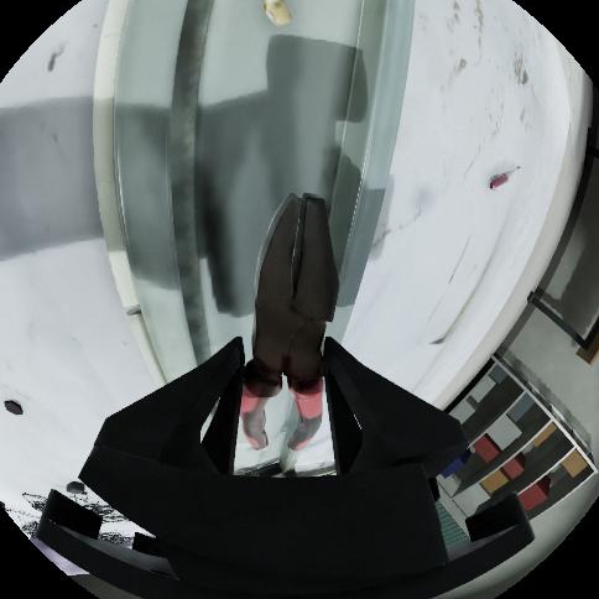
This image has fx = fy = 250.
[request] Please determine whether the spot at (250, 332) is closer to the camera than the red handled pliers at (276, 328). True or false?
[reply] False
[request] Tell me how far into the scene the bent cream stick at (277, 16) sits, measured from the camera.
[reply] 55mm
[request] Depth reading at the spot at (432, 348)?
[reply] 421mm
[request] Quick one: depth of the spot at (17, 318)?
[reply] 76mm
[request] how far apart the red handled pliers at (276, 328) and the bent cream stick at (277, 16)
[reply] 131mm
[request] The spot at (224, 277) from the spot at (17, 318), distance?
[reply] 132mm
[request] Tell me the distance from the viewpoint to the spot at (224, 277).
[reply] 130mm
